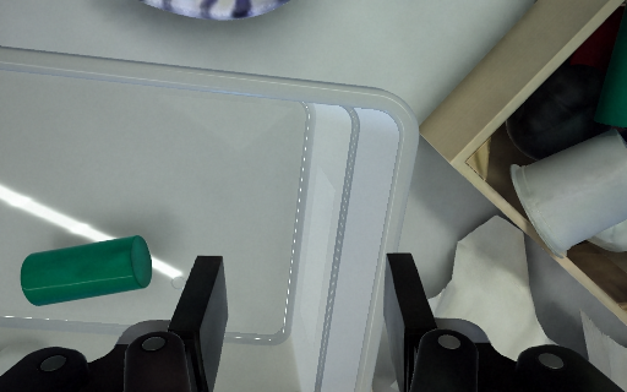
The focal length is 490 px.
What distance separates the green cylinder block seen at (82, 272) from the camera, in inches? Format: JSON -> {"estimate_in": 10.2}
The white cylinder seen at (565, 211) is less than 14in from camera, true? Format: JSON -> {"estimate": true}
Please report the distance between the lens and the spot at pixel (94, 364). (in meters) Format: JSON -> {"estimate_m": 0.105}
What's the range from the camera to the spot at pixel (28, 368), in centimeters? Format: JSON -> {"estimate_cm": 9.6}
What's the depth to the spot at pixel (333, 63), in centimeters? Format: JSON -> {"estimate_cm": 25.6}
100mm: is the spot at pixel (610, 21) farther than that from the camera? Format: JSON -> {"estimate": true}
